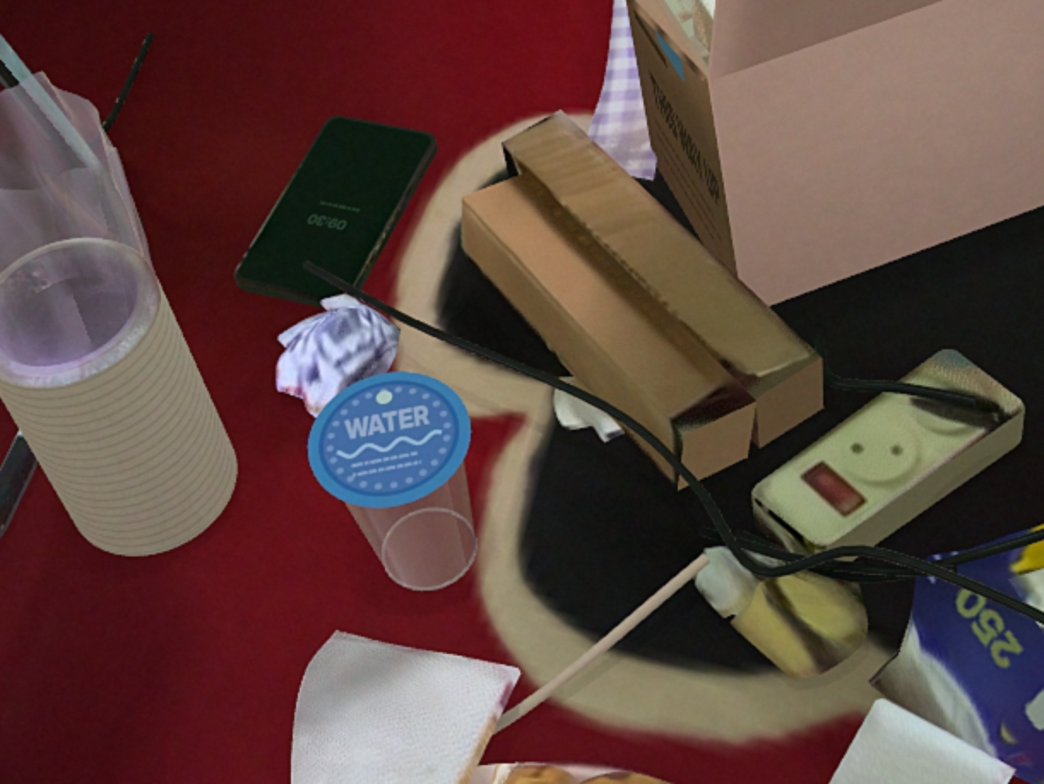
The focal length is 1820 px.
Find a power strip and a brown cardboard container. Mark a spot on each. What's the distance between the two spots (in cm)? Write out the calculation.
Power strip: pixel (919, 435), depth ≈ 91.0 cm
Brown cardboard container: pixel (692, 394), depth ≈ 93.0 cm
Difference in the image plane ≈ 11.3 cm
Depth difference = 93.0 − 91.0 = 2.0 cm
Distance = √(difference in the image plane² + depth difference²) = √(11.3² + 2.0²) = 11.5 cm
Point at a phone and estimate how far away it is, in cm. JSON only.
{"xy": [387, 168], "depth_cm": 112.9}
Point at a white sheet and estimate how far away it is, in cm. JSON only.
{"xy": [365, 697], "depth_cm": 87.3}
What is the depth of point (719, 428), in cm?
92.4
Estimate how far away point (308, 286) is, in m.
1.076
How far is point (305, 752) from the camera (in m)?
0.862
